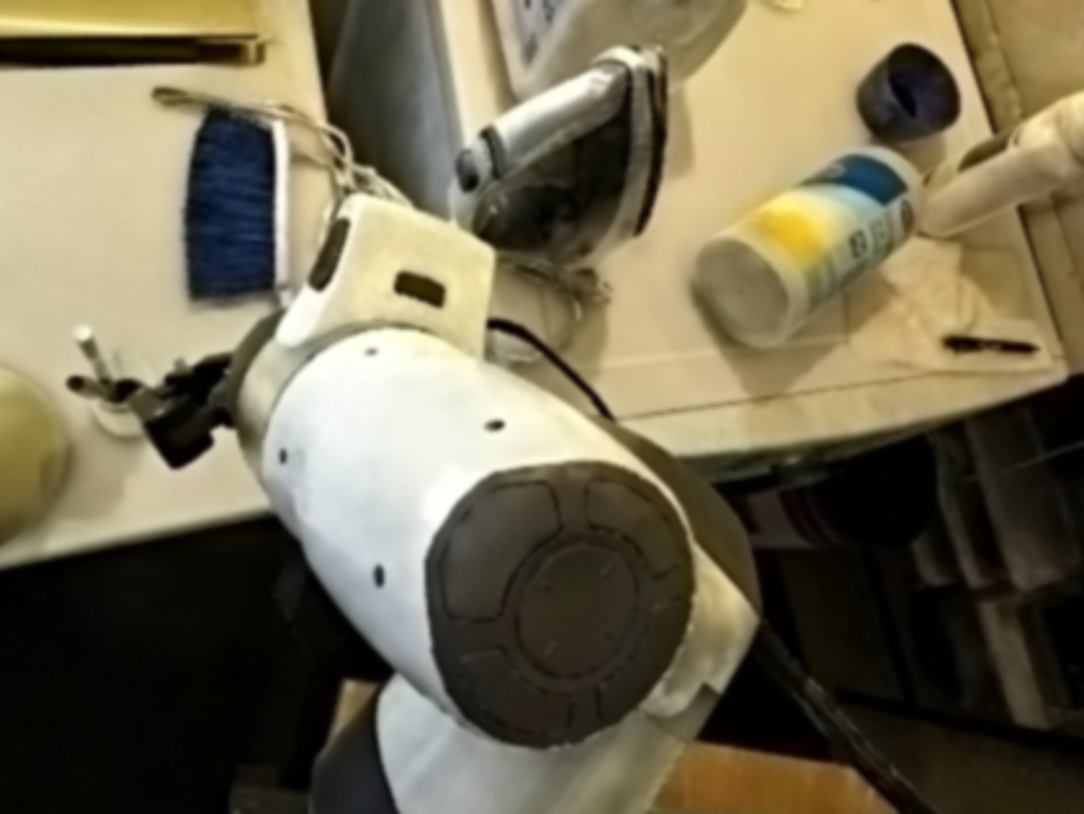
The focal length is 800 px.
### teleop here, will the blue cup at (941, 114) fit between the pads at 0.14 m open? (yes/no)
Yes.

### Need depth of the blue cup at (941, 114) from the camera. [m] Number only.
0.904

